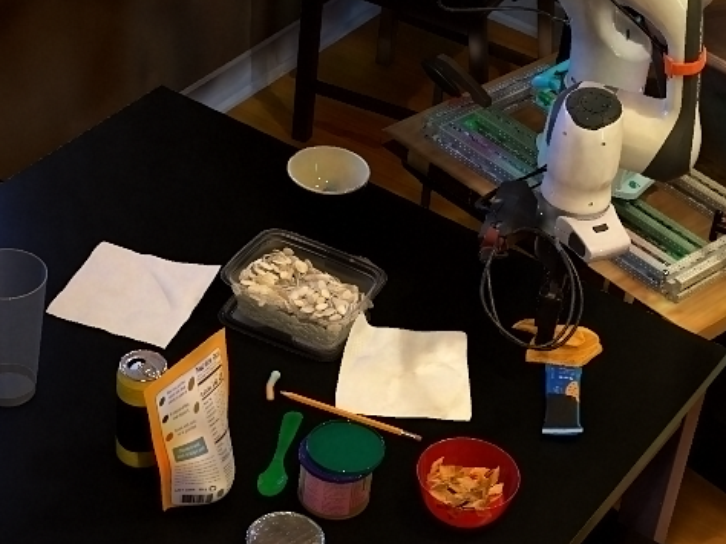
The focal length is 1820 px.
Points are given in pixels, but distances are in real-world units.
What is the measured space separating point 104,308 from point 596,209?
0.639 meters

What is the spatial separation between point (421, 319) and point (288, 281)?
18.1 cm

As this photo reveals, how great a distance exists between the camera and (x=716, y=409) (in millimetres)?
3080

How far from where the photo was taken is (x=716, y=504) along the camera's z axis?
126.98 inches

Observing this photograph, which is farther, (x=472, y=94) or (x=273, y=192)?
(x=472, y=94)

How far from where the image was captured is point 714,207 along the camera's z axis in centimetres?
262.6

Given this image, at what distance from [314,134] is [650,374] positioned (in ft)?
6.042

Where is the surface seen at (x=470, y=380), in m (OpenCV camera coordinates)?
(0.136, 0.137, 2.292)

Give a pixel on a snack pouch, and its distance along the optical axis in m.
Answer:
[198, 397], 2.015 m

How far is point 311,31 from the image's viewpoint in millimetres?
3850

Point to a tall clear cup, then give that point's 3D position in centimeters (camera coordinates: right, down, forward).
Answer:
(16, 334), at (-39.6, 7.2, 210.2)

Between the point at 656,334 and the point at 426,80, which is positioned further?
the point at 426,80

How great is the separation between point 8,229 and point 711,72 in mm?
1033

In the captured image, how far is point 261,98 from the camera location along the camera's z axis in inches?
163.48

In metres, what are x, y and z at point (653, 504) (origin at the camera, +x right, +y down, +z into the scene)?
(0.403, 0.323, 2.520)

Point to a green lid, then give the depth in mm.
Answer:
[351,448], 2078 mm

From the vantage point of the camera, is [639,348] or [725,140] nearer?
[639,348]

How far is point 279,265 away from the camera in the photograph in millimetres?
2376

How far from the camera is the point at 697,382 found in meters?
2.329

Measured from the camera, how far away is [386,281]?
2439 mm

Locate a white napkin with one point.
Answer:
(395,388)
